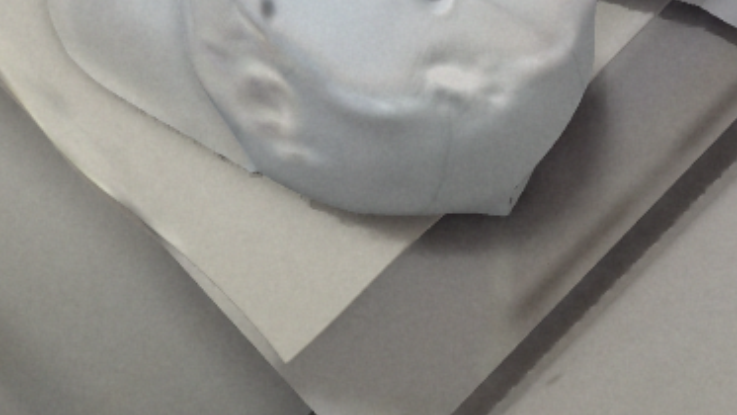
What's the depth of the spot at pixel x=601, y=10 in this frame (cm)? No need to be exact.
The camera is 49 cm from the spot at pixel x=601, y=10.
Distance to the spot at pixel x=202, y=202 exceeds distance to the spot at pixel x=532, y=125 by how much (cm)? No need to be exact.
by 6 cm
What's the camera depth reading for the spot at pixel x=558, y=202 (cm)? No need to be exact.
It's about 47 cm away.
Which one is more distant from the lens: the spot at pixel x=714, y=255 or the spot at pixel x=635, y=105?
the spot at pixel x=635, y=105
Camera-to-spot at pixel x=411, y=362 range (cm)? No need to be exact.
About 45 cm from the camera.
In the actual world, the spot at pixel x=411, y=362 is how far from the spot at pixel x=532, y=125 (cm)? No need to be exact.
~14 cm
